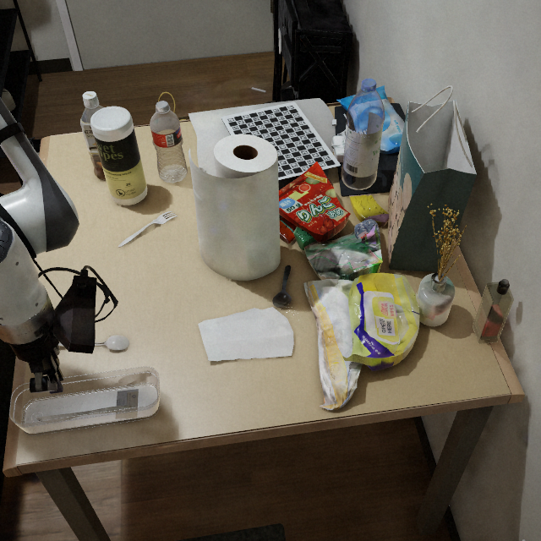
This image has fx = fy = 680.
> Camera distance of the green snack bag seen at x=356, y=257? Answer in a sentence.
The green snack bag seen at x=356, y=257 lies at roughly 1.36m from the camera.
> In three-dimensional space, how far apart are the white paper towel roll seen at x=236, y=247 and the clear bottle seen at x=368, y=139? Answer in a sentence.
Measured in 3D, the distance from the white paper towel roll seen at x=236, y=247 to the clear bottle seen at x=368, y=139 is 0.38m.
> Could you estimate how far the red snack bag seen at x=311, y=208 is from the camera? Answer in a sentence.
Relative to the camera, the red snack bag seen at x=311, y=208 sits at a depth of 1.44m.
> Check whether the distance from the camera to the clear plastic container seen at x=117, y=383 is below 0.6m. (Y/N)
N
